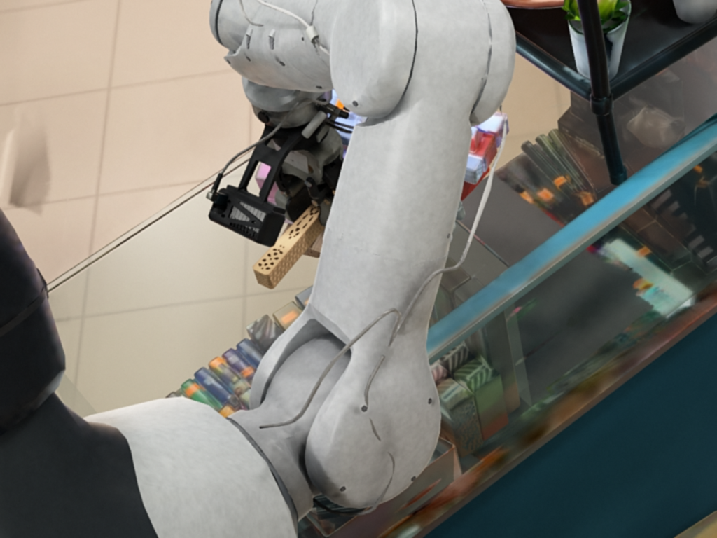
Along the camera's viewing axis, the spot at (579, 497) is 7 ft out.
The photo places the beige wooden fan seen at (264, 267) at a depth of 5 ft.
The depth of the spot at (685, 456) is 7 ft.
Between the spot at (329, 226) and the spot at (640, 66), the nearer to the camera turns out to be the spot at (329, 226).
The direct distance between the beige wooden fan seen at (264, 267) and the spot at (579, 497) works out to 2 ft.
